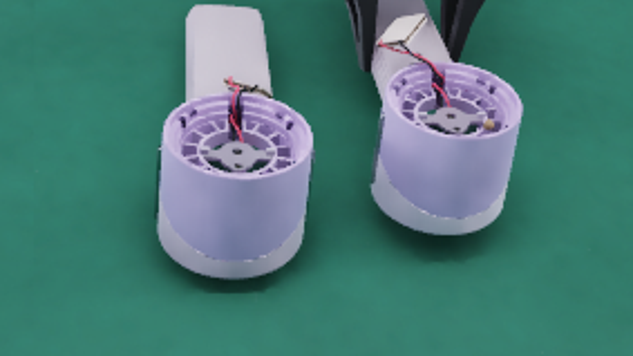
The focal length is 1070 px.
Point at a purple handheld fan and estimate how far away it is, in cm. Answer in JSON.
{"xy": [441, 117], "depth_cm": 49.7}
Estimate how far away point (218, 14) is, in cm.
57.7
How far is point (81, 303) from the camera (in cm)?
45.4
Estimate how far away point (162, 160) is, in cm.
45.8
